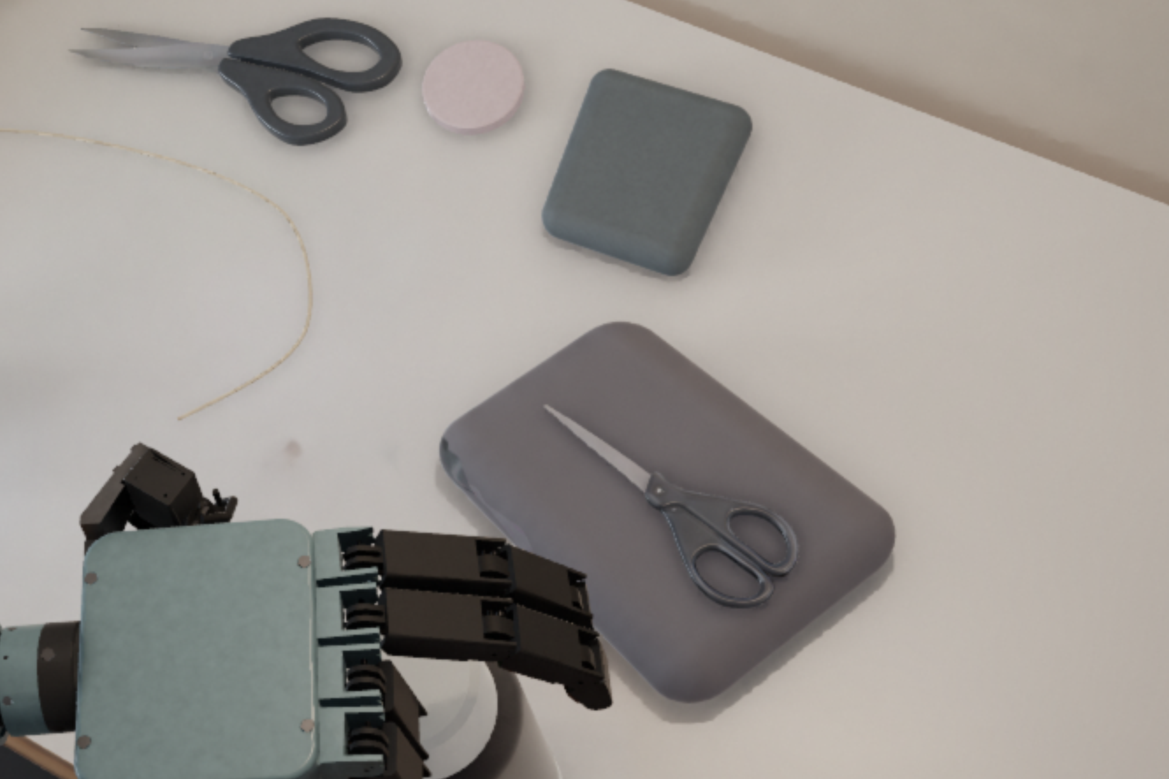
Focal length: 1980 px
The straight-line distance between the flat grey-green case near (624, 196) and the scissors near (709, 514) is twenty-three centimetres.
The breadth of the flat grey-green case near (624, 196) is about ten centimetres.
